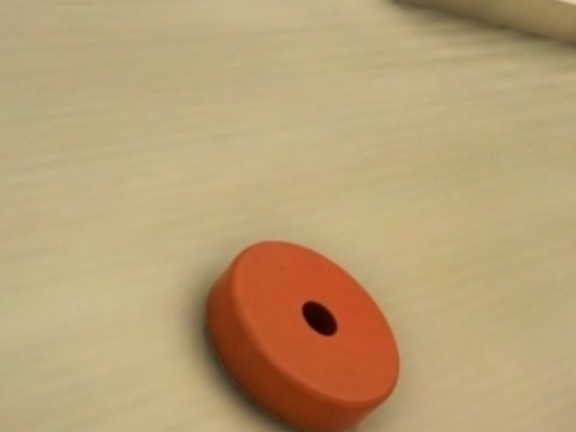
| pixel [406, 246] depth (from camera) (inches) | 12.4 |
| far object pixel [351, 60] vs pixel [125, 428] | pixel [351, 60] |
| more distant: pixel [382, 164] or pixel [231, 406] | pixel [382, 164] |
| pixel [9, 380] → pixel [231, 406] length (inches) | 1.7 |
| pixel [279, 334] camera distance (inches) | 9.9 |
| measured depth of pixel [9, 380] (inches) | 8.8 |
